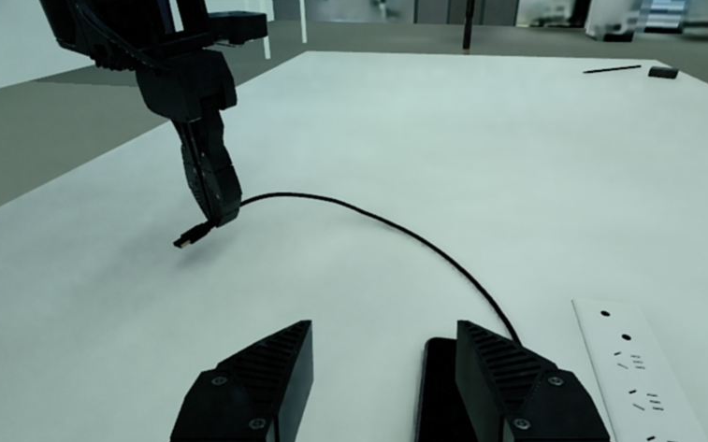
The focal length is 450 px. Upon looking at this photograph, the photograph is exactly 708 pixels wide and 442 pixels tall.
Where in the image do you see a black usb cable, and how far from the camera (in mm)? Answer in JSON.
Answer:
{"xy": [512, 331], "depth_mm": 402}

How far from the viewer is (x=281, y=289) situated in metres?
0.47

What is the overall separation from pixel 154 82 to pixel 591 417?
0.44 metres

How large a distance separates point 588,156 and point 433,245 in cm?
45.5

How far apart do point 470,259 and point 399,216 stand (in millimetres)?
131

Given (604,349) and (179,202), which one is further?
(179,202)

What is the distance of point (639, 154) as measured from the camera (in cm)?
81.4

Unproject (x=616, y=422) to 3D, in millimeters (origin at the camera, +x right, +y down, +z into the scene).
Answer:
(193, 148, 317)

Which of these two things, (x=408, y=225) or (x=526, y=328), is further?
(x=408, y=225)

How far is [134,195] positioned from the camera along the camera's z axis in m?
0.68

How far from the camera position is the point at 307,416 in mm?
335

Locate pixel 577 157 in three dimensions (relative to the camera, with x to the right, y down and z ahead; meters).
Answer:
(0.406, -0.115, 0.805)

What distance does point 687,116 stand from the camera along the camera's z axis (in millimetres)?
1034

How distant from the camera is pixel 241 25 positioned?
1.534 feet

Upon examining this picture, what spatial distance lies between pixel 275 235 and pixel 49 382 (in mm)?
273

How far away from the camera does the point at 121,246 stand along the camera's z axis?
0.56m

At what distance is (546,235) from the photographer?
56.4cm
